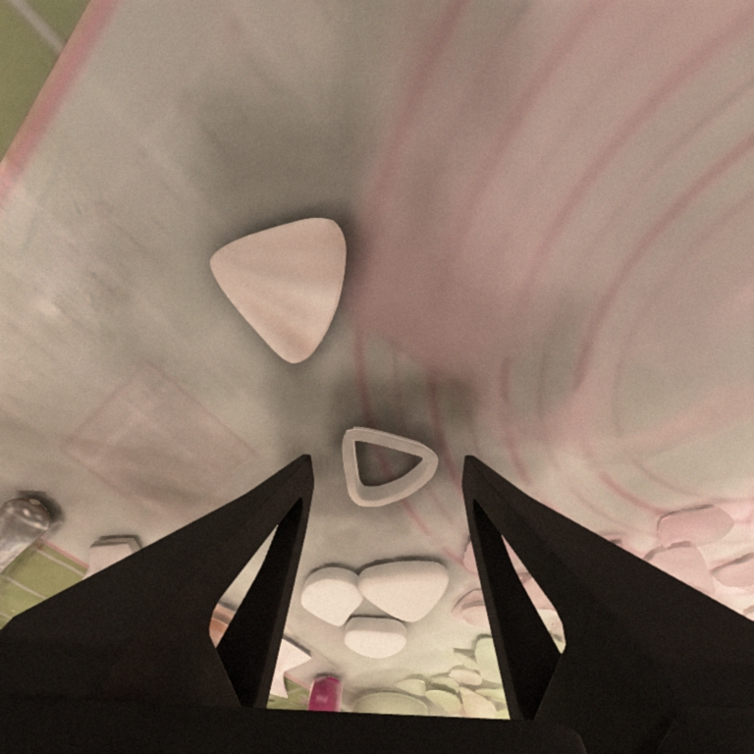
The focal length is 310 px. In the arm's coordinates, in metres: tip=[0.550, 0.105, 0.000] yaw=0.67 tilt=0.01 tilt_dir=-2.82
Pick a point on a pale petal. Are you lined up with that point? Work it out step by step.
Pale petal: at (470, 697)
Where the gripper would land: (387, 447)
Error right in the picture ≈ 0.049 m
Error up in the picture ≈ -0.187 m
Picture right, in the arm's axes = (cos(yaw), sin(yaw)) = (cos(0.67), sin(0.67)) = (0.784, 0.621)
Picture up, in the arm's axes = (-sin(yaw), cos(yaw)) = (-0.621, 0.784)
Move = error right × picture right + error up × picture up = 0.049 × (0.784, 0.621) + (-0.187) × (-0.621, 0.784) = (0.155, -0.116) m
Target = tip + move = (0.550, 0.105) + (0.155, -0.116) = (0.705, -0.011) m
Length of the move = √(0.155² + (-0.116)²) = 0.194 m
Lined up (within 0.02 m)? 0.194 ≥ 0.02, so no
